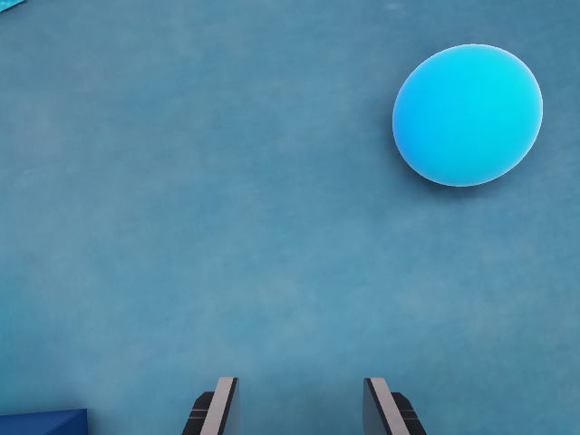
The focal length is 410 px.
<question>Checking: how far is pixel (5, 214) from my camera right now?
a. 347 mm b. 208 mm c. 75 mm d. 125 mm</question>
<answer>b. 208 mm</answer>
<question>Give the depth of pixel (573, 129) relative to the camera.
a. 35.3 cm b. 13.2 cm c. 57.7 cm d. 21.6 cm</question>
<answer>d. 21.6 cm</answer>
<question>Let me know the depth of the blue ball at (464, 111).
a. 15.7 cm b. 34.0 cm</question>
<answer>a. 15.7 cm</answer>
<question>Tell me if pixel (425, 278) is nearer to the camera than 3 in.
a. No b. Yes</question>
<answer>a. No</answer>
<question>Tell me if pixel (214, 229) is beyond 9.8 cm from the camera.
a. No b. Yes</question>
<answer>b. Yes</answer>
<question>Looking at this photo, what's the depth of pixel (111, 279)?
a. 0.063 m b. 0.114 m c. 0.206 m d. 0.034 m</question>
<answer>c. 0.206 m</answer>
